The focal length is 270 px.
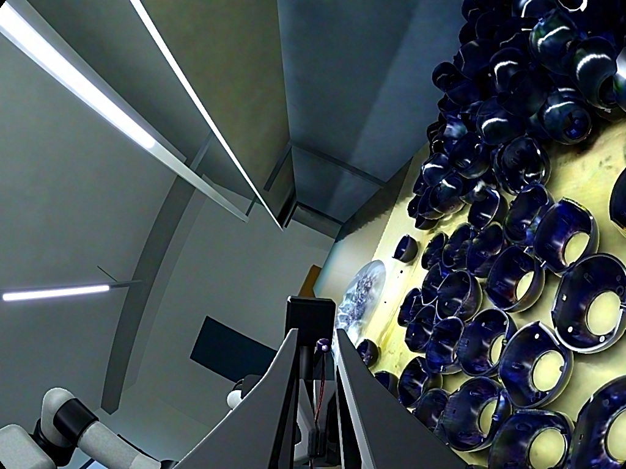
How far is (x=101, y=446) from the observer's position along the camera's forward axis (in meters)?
0.250

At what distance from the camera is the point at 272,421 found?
0.167 ft

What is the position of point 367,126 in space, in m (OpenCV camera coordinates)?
(0.199, -0.396, 0.910)

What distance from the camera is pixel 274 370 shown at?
0.237 ft

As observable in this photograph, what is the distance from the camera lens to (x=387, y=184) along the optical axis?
1.253 m

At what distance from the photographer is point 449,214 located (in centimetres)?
45.4

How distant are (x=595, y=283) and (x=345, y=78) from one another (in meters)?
0.781

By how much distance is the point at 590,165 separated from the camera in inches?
5.80

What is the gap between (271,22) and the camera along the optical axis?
0.524 metres

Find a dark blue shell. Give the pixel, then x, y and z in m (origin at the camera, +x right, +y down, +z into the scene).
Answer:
(464,439), at (0.133, 0.179, 0.157)

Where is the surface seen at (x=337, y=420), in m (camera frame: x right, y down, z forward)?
(0.017, 0.132, 0.157)

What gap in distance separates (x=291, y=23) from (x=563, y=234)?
0.734 meters

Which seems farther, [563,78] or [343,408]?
[563,78]

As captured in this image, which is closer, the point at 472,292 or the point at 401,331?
the point at 472,292

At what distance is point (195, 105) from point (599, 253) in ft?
5.637

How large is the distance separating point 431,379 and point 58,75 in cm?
90.0

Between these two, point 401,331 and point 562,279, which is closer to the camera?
point 562,279

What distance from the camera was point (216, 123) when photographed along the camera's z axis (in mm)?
581
